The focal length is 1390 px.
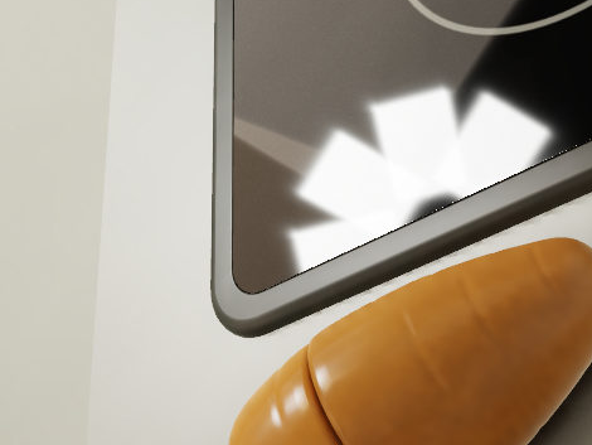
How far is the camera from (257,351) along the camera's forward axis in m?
0.294

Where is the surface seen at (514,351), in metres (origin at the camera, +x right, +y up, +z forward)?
(0.034, -0.020, 0.215)

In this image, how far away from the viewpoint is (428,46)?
0.287 metres

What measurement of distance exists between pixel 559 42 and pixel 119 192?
0.133 meters

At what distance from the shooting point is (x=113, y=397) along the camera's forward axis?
32.2 cm

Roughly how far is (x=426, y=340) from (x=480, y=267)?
0.015 m

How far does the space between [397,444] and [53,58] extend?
1.505 ft

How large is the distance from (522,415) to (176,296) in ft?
0.391

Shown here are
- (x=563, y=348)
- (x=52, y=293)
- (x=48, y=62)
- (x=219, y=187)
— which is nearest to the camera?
(x=563, y=348)

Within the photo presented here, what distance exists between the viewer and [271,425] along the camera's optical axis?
0.746 ft

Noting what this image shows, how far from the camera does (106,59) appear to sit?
24.09 inches

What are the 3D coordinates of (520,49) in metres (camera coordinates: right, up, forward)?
(0.044, 0.034, 0.268)

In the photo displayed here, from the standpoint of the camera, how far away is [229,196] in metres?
0.315

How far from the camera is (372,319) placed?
226mm

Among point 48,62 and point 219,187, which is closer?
point 219,187

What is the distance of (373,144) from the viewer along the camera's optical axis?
288mm

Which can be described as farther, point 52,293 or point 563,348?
point 52,293
